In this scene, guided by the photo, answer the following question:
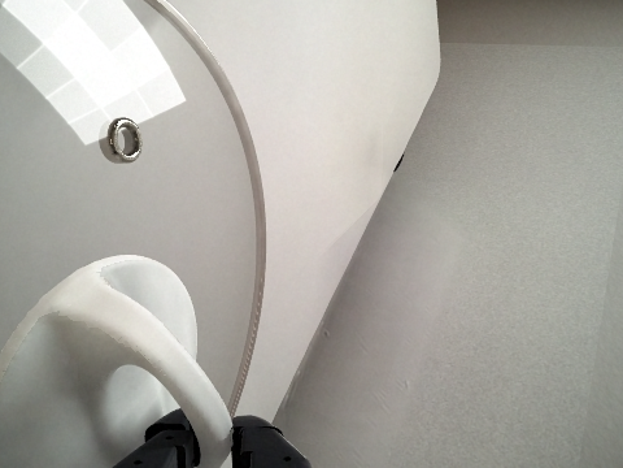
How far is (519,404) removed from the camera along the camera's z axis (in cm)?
51.2

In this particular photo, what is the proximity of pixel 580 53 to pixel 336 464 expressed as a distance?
66.1cm

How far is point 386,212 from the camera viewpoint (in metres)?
0.71

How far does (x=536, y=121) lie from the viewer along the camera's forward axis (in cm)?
75.7

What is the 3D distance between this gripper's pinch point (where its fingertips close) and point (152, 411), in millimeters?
28

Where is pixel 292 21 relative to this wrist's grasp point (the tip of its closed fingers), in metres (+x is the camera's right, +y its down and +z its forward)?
(-0.005, -0.212, 0.335)

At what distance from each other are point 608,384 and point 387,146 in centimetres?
35.5

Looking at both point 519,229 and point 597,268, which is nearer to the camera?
point 597,268

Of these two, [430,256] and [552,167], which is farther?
[552,167]

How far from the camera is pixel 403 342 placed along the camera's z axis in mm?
580

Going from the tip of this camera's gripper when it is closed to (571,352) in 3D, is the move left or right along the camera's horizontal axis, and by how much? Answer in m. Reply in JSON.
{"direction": "right", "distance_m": 0.246}

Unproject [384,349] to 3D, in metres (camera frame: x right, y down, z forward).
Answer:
(0.072, 0.113, 0.579)

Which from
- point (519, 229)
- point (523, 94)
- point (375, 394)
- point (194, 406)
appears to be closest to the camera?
point (194, 406)

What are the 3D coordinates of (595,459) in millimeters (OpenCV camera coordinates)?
(226, 179, 469)

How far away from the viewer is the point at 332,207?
60.1cm

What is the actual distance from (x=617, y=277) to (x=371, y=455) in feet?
0.97

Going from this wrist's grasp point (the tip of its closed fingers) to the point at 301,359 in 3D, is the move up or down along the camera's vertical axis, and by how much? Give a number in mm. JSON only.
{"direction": "down", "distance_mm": 83}

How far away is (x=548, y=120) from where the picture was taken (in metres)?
0.75

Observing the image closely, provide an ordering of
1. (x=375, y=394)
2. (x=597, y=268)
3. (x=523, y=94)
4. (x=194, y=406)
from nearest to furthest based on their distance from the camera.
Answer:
(x=194, y=406) < (x=375, y=394) < (x=597, y=268) < (x=523, y=94)

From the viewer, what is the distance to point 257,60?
1.430 ft

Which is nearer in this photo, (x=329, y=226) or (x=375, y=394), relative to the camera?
(x=375, y=394)

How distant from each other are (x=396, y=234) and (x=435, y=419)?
22.7 centimetres

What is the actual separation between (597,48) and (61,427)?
35.35 inches

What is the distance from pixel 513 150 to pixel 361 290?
27.4 centimetres

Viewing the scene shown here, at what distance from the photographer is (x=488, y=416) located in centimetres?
51.1

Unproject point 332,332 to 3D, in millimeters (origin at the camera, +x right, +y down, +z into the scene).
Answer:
(22, 101, 606)

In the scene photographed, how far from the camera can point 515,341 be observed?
553mm
